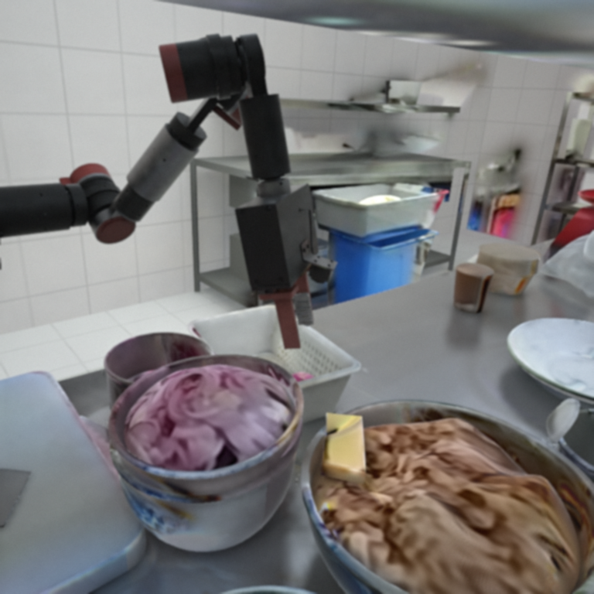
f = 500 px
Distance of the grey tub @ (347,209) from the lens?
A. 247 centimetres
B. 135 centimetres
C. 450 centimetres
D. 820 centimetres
A.
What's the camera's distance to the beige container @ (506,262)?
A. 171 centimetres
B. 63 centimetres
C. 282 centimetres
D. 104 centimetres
D.
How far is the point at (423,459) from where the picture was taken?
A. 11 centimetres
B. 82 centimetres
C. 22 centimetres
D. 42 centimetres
D.
